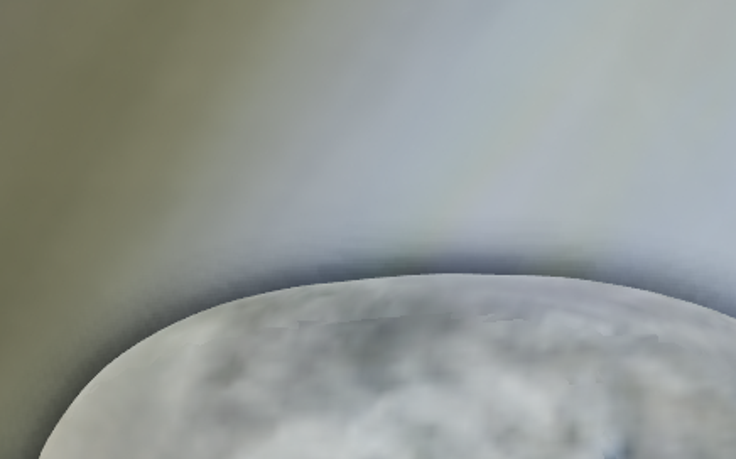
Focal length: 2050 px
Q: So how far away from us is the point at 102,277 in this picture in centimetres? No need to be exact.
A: 12 centimeters.
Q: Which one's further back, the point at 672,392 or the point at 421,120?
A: The point at 421,120.
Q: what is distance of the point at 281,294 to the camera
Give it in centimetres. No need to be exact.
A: 10 centimeters.
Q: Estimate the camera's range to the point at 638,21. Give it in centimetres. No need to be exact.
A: 12 centimeters.
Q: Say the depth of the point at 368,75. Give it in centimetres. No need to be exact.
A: 12 centimeters.
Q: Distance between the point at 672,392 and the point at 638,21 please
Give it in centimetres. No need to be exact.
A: 3 centimeters.
